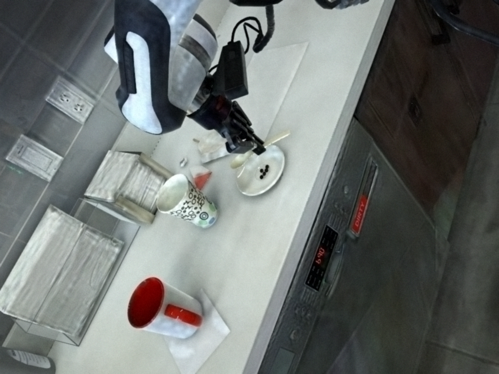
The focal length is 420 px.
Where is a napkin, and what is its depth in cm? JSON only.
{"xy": [185, 348], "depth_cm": 77.1}
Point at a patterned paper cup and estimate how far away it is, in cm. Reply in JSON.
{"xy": [170, 201], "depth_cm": 88.5}
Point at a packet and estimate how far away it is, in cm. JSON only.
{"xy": [201, 172], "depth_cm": 100.2}
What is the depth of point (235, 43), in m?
0.747
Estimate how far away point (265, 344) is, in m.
0.714
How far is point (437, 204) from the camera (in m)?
1.277
